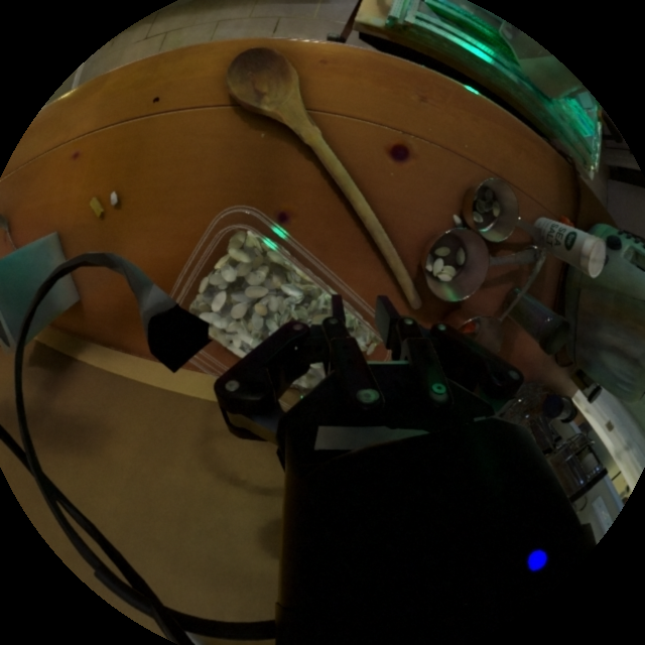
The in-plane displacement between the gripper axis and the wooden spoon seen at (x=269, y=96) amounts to 0.07 metres to the left and 0.17 metres up.
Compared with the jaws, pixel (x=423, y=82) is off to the right.
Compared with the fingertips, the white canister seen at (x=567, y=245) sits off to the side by 0.22 metres to the right.
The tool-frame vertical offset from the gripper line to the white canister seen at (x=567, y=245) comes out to 0.07 metres up.
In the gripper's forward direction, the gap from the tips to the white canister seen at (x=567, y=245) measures 0.01 metres.
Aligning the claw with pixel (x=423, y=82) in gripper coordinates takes 0.07 metres to the right and 0.20 metres up.
